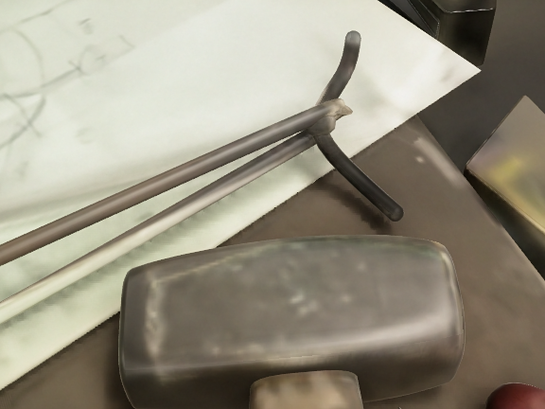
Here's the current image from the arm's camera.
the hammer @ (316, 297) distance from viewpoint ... 0.231 metres.
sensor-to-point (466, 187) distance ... 0.308 metres.
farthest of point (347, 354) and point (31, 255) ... Point (31, 255).
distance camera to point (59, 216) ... 0.302 metres.
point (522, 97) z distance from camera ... 0.340 metres.
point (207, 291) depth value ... 0.235 metres.
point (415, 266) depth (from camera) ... 0.237 metres.
